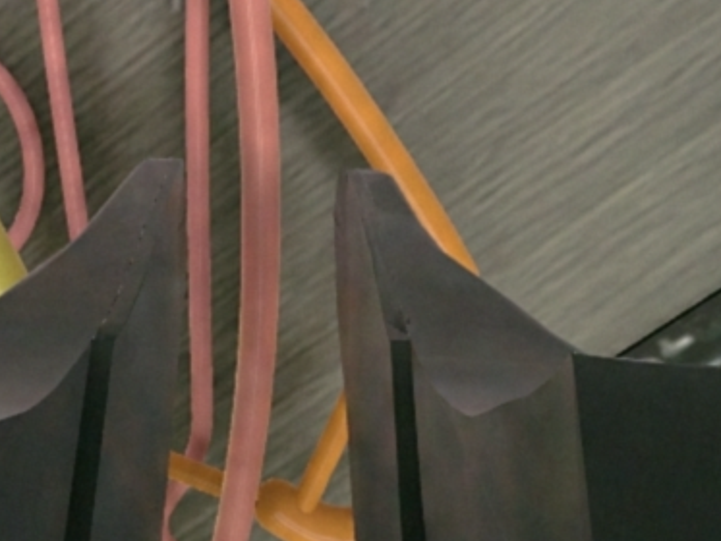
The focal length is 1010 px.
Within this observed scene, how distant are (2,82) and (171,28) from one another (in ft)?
0.10

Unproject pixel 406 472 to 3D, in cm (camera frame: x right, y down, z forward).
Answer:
(0.4, 1.6, 8.3)

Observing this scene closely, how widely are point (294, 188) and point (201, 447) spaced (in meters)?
0.05

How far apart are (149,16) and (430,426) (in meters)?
0.12

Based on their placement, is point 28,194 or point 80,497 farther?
point 28,194

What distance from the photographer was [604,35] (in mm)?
188

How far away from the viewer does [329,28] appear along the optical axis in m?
0.18

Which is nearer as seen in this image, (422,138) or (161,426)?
(161,426)

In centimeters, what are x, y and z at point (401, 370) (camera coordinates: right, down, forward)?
(0.3, 0.8, 8.7)

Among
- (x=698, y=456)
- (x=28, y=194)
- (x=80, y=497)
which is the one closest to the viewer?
(x=698, y=456)

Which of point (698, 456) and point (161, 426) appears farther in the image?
point (161, 426)

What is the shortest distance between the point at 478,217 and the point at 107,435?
0.413ft

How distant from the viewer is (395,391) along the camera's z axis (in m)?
0.09

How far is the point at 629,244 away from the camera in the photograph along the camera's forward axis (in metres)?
0.20

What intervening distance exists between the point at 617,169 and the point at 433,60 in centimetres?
4.1

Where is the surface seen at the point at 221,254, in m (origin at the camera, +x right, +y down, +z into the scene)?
(-0.027, -0.003, 0.195)

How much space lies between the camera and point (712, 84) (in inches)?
7.58

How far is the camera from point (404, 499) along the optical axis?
8.2cm

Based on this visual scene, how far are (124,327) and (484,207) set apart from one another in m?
0.12

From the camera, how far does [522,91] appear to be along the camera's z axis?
0.623 feet

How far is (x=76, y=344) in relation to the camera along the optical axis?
81 mm

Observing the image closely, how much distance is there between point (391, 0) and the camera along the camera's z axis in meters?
0.18

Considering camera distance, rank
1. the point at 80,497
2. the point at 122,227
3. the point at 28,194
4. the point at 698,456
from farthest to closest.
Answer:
1. the point at 28,194
2. the point at 122,227
3. the point at 80,497
4. the point at 698,456
